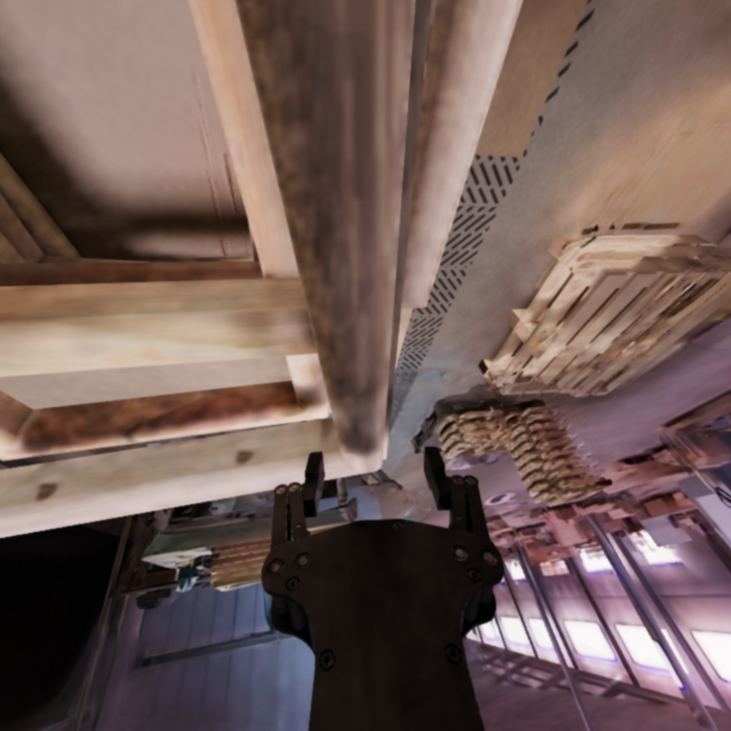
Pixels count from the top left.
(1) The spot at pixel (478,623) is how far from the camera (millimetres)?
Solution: That's 105 mm.
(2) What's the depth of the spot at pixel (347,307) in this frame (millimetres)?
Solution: I'd say 84 mm.
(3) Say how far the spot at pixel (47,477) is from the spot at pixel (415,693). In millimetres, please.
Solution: Straight line: 255 mm.
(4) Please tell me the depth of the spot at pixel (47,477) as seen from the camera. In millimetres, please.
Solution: The spot at pixel (47,477) sits about 186 mm away.
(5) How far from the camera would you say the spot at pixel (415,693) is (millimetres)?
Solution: It's roughly 73 mm from the lens.
